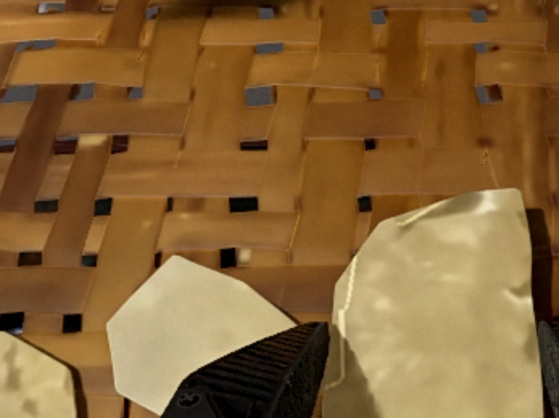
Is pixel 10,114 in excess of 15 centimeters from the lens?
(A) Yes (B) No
A
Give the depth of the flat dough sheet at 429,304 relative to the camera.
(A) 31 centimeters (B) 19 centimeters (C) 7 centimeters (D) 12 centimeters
B
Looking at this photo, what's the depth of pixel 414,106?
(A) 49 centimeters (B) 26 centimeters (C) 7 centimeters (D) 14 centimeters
B
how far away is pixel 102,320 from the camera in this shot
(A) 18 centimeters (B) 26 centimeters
B
